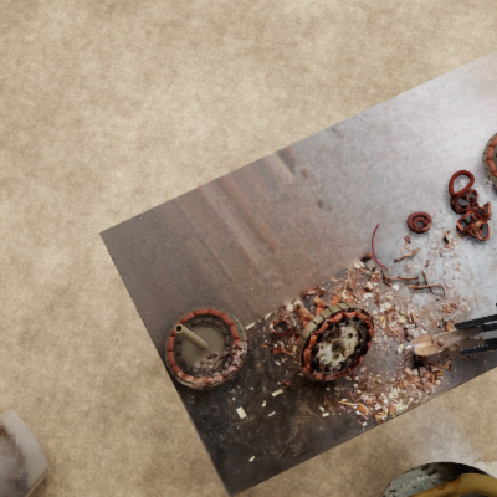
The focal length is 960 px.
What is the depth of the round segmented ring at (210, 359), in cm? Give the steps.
Physical size: about 15.5 cm
Edges: (206, 305), (206, 389)
Apparent size = 389 - 305 = 84 px
Depth = focal length * physical size / apparent size = 960 * 15.5 / 84 = 177.1 cm
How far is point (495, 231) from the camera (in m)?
1.824
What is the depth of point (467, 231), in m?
1.812
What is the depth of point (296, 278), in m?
1.817
